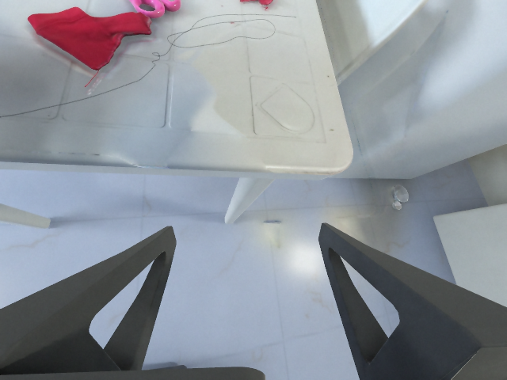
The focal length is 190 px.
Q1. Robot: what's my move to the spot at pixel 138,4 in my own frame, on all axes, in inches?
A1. left: 5.3, up: 6.4 and forward: 9.4

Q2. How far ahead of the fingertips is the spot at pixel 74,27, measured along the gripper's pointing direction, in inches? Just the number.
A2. 7.3

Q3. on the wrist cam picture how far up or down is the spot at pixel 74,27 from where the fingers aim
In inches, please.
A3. up: 5.2

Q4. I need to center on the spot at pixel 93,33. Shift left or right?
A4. left

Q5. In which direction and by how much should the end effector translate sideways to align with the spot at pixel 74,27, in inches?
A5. left: 7.4

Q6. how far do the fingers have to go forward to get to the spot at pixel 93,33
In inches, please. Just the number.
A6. 7.4

